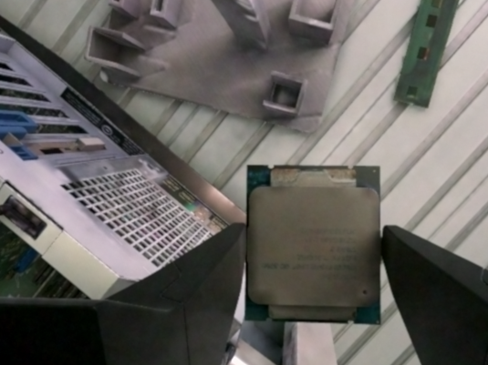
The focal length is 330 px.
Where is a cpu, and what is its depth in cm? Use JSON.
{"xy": [329, 278], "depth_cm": 10.7}
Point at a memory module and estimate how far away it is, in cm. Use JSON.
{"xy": [428, 19], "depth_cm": 28.7}
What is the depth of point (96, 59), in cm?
26.7
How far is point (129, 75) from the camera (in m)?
0.306
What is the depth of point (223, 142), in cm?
31.1
